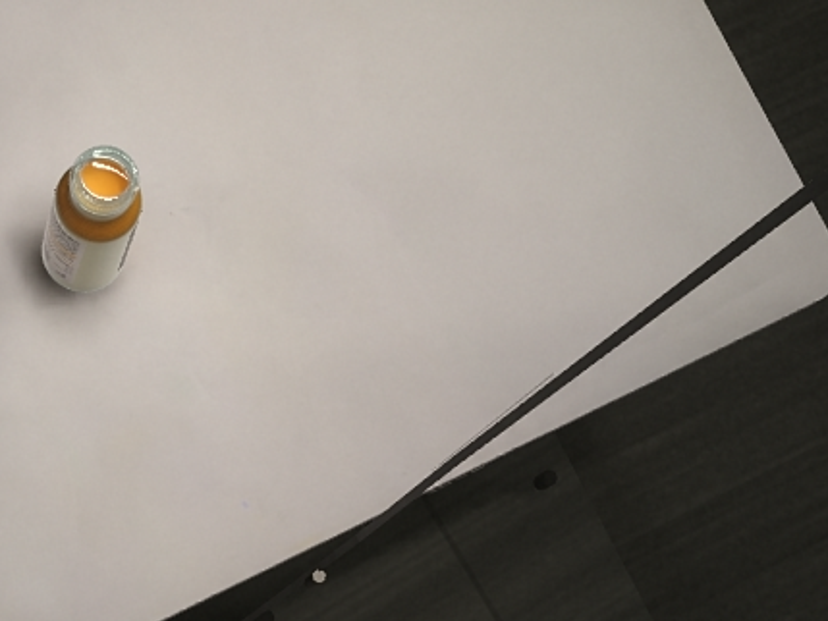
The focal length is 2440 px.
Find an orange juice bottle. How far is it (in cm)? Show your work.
Pixel: (95, 195)
Opposite edges: (52, 204), (134, 232)
Size in pixels = sqrt((134 - 52)^2 + (232 - 204)^2) = 87 px
True size: about 5.3 cm
Depth = focal length * true size / size in pixels = 2440 * 5.3 / 87 = 148.6 cm
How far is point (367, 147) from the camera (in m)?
1.632
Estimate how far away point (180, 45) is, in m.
1.631
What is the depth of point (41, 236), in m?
1.591
